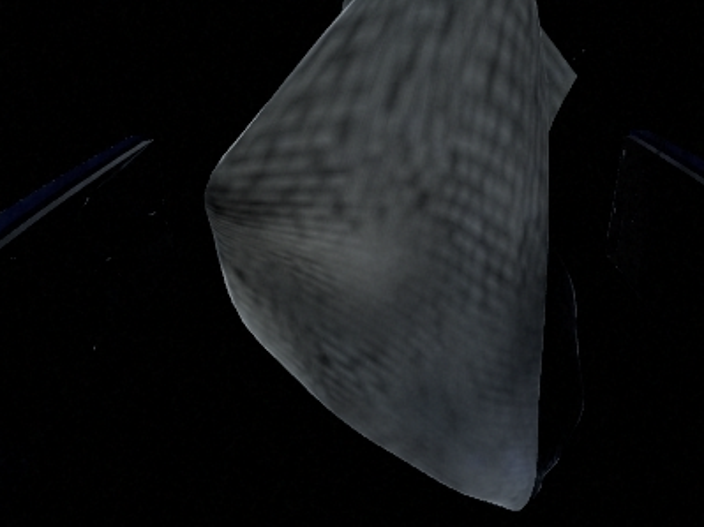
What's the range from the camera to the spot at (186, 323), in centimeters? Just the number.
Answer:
14.8
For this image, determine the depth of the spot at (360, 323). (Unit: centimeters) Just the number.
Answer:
8.8
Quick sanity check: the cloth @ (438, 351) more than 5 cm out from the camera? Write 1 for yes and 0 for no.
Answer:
1
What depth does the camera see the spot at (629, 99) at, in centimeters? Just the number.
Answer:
14.4
